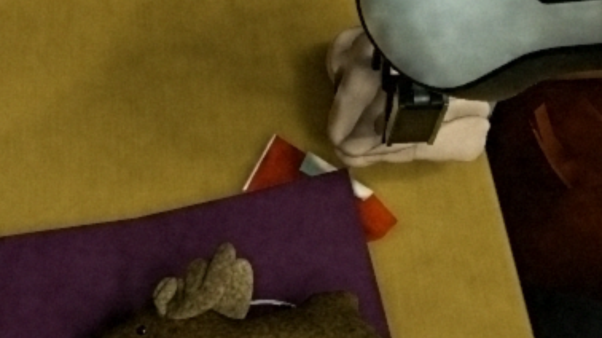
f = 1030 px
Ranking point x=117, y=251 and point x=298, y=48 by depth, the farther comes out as point x=298, y=48.
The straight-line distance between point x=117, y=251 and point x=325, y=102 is 208 mm.
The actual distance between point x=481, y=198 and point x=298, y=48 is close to 194 mm.
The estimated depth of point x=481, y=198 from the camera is 784 mm.
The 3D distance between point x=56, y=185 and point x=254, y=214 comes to 149 mm.
